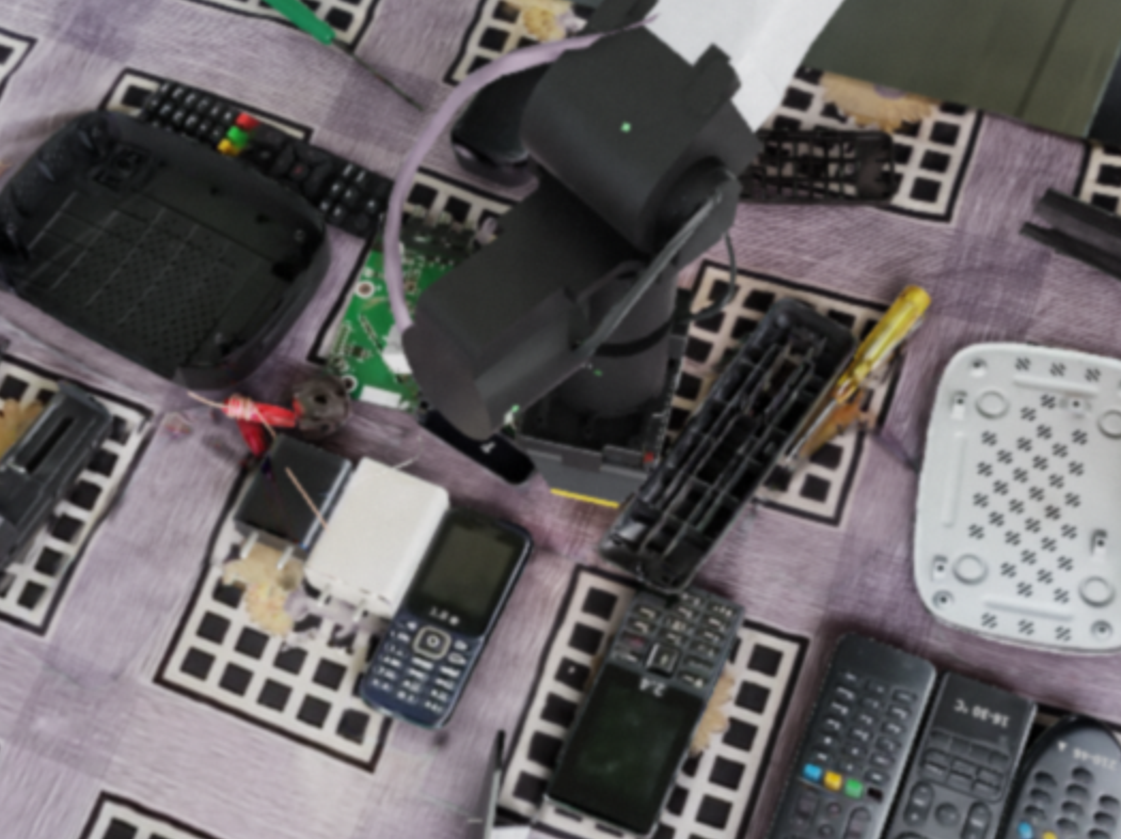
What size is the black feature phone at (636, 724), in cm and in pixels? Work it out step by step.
Actual size ≈ 13.1 cm
Edges: (595, 821), (696, 587)
Apparent size = sqrt((696 - 595)^2 + (821 - 587)^2) = 255 px
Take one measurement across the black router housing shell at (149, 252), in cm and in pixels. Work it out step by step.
Actual size ≈ 13.0 cm
Edges: (99, 345), (208, 147)
Apparent size = sqrt((208 - 99)^2 + (345 - 147)^2) = 226 px
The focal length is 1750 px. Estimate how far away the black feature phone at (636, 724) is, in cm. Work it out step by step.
Depth = focal length * actual size / apparent size = 1750 * 13.1 / 255 = 89.9 cm
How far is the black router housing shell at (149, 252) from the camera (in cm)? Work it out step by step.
Depth = focal length * actual size / apparent size = 1750 * 13.0 / 226 = 100.7 cm
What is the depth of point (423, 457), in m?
0.94
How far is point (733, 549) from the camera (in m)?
0.91
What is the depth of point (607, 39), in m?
0.67
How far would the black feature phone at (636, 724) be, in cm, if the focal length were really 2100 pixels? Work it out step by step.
Depth = focal length * actual size / apparent size = 2100 * 13.1 / 255 = 107.9 cm
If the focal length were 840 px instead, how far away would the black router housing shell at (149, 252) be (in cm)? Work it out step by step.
Depth = focal length * actual size / apparent size = 840 * 13.0 / 226 = 48.3 cm
